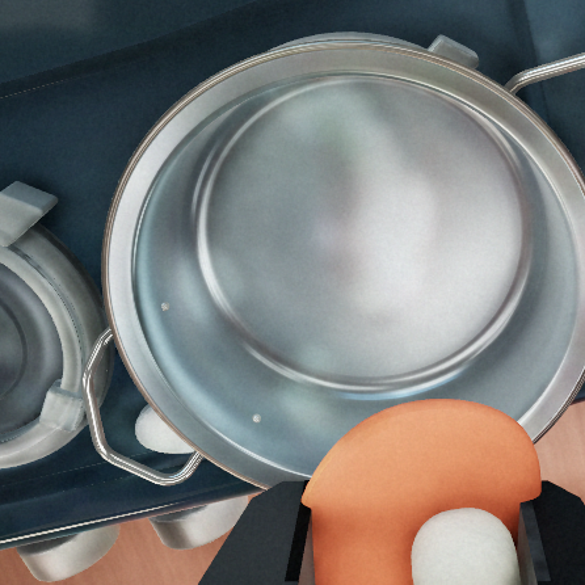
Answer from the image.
Distance from the claw tips to the silver pot seen at x=316, y=172 is estimated at 83mm.
